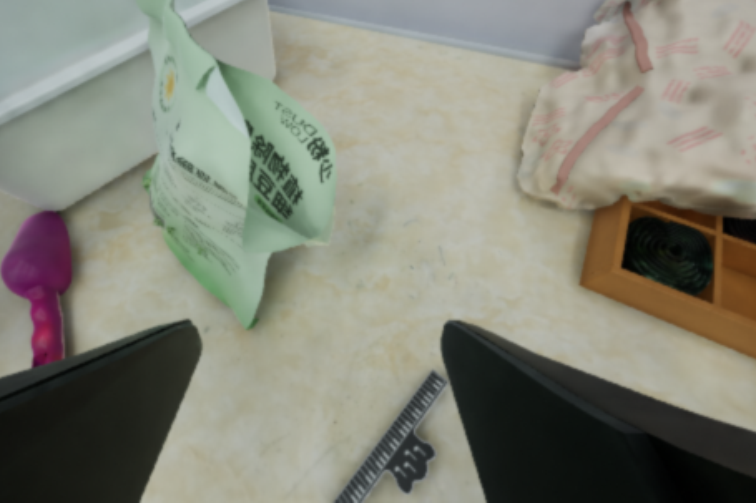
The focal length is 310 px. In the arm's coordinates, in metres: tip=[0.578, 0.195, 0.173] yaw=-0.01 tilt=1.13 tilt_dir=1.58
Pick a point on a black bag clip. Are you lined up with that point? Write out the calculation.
Black bag clip: pixel (409, 459)
Where the gripper would land if lowered vertically: (345, 360)
Error right in the image ≈ 0.056 m
Error up in the image ≈ -0.079 m
Image right, in the arm's axes = (cos(yaw), sin(yaw)) = (cos(-0.01), sin(-0.01)) = (1.000, -0.010)
Image up, in the arm's axes = (-sin(yaw), cos(yaw)) = (0.010, 1.000)
Move = error right · image right + error up · image up = 0.056 · (1.000, -0.010) + (-0.079) · (0.010, 1.000) = (0.055, -0.080) m
Goal = tip + move = (0.578, 0.195) + (0.055, -0.080) = (0.633, 0.115) m
Distance to move = √(0.055² + (-0.080)²) = 0.097 m
Lined up (within 0.02 m)? 0.097 ≥ 0.02, so no
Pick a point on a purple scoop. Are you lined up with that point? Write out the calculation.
Purple scoop: pixel (42, 276)
Where the gripper would land if lowered vertically: (345, 360)
Error right in the image ≈ -0.323 m
Error up in the image ≈ 0.083 m
Image right, in the arm's axes = (cos(yaw), sin(yaw)) = (cos(-0.01), sin(-0.01)) = (1.000, -0.010)
Image up, in the arm's axes = (-sin(yaw), cos(yaw)) = (0.010, 1.000)
Move = error right · image right + error up · image up = -0.323 · (1.000, -0.010) + 0.083 · (0.010, 1.000) = (-0.322, 0.086) m
Goal = tip + move = (0.578, 0.195) + (-0.322, 0.086) = (0.256, 0.281) m
Distance to move = √((-0.322)² + 0.086²) = 0.333 m
Lined up (within 0.02 m)? 0.333 ≥ 0.02, so no
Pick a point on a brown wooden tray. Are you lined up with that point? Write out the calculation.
Brown wooden tray: pixel (735, 319)
Where the gripper would land if lowered vertically: (345, 360)
Error right in the image ≈ 0.349 m
Error up in the image ≈ 0.031 m
Image right, in the arm's axes = (cos(yaw), sin(yaw)) = (cos(-0.01), sin(-0.01)) = (1.000, -0.010)
Image up, in the arm's axes = (-sin(yaw), cos(yaw)) = (0.010, 1.000)
Move = error right · image right + error up · image up = 0.349 · (1.000, -0.010) + 0.031 · (0.010, 1.000) = (0.349, 0.028) m
Goal = tip + move = (0.578, 0.195) + (0.349, 0.028) = (0.927, 0.223) m
Distance to move = √(0.349² + 0.028²) = 0.350 m
Lined up (within 0.02 m)? 0.350 ≥ 0.02, so no
